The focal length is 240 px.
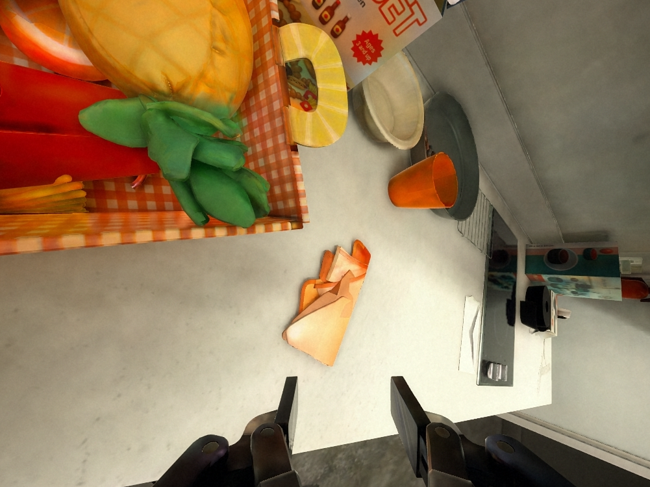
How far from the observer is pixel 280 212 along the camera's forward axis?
0.167m

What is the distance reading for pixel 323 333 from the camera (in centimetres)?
27.2

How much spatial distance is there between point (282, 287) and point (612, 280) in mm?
1108

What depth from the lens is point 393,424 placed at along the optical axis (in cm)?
36.9

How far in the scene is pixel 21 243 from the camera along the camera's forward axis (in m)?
0.080

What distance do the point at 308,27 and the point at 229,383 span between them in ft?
0.940

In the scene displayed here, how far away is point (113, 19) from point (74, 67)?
0.068 metres

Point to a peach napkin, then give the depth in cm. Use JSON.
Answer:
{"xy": [319, 310], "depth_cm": 27.1}

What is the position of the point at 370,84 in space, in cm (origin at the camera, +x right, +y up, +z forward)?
(7.0, 24.4, 36.7)

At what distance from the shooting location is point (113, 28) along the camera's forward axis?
10.0 cm

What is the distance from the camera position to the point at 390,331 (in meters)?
0.374

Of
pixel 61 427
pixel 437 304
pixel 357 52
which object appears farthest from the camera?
pixel 437 304

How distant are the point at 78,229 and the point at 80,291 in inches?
3.73

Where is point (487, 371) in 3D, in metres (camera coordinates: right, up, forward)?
(0.406, -0.321, 0.604)

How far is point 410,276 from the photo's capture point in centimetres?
41.8

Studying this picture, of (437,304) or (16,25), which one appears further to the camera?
(437,304)

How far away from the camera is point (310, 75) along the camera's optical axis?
0.229 meters

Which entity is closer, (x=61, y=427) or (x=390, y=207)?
(x=61, y=427)

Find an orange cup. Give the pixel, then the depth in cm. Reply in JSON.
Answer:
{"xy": [426, 189], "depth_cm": 32.6}
